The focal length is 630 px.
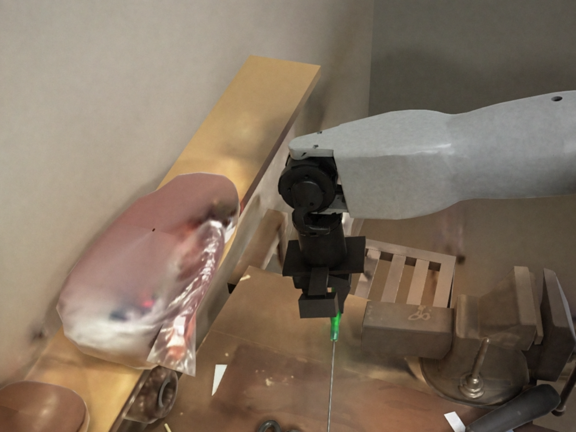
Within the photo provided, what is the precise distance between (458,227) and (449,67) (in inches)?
22.41

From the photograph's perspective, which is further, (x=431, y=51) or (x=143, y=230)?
(x=431, y=51)

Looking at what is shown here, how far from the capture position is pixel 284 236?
48.97 inches

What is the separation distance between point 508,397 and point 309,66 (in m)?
0.617

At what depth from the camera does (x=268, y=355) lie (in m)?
0.949

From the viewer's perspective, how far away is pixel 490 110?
2.111ft

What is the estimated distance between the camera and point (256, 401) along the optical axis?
89.7cm

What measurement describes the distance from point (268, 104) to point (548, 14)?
4.482ft

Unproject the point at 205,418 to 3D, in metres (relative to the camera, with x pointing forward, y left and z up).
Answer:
(0.882, 0.116, -0.283)

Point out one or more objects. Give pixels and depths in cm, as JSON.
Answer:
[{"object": "green-handled screwdriver", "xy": [334, 332], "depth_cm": 83.1}]

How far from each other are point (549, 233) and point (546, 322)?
1474 mm

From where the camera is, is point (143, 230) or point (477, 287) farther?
point (477, 287)

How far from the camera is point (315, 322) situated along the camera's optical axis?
99.1cm

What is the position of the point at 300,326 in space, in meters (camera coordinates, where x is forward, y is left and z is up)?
(0.988, -0.019, -0.173)

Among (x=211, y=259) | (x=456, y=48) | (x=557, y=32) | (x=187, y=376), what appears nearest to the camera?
(x=211, y=259)

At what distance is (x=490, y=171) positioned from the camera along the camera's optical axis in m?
0.628

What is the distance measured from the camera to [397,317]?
2.882 feet

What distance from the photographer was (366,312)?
2.907 ft
